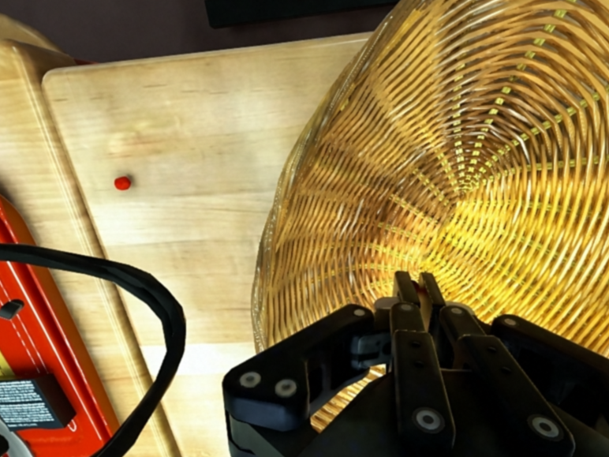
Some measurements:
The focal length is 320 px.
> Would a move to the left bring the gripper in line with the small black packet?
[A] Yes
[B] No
A
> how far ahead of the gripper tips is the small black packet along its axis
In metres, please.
0.013 meters
